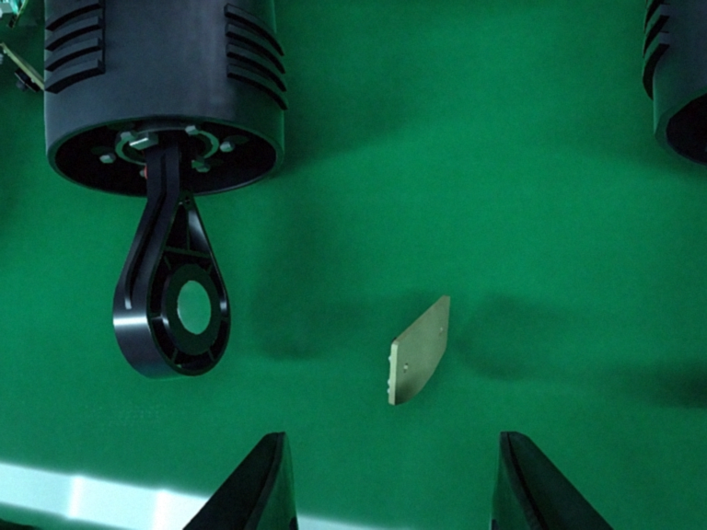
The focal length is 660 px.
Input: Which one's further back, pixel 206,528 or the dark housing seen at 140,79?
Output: The dark housing seen at 140,79
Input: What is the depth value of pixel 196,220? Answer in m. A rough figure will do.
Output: 0.16 m
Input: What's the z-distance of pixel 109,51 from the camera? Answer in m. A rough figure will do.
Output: 0.14 m
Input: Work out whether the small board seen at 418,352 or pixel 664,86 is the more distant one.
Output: The small board seen at 418,352
